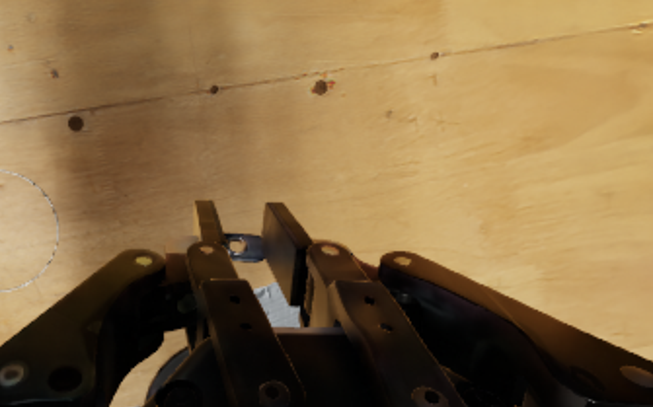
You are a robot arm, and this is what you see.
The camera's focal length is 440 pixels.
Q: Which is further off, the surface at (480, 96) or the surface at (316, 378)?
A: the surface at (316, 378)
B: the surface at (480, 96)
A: B: the surface at (480, 96)
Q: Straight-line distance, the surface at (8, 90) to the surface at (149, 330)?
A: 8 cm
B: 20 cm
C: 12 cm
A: B: 20 cm
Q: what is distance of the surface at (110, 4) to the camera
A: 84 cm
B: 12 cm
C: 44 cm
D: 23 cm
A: D: 23 cm
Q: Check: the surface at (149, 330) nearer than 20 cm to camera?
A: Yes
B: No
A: A: Yes
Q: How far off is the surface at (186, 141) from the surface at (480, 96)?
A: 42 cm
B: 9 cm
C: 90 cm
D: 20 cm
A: D: 20 cm
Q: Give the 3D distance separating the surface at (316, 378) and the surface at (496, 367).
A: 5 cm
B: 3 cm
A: A: 5 cm
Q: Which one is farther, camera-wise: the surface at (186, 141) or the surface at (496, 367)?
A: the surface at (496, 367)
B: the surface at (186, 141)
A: B: the surface at (186, 141)
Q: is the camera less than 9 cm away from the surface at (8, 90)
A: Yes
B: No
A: B: No
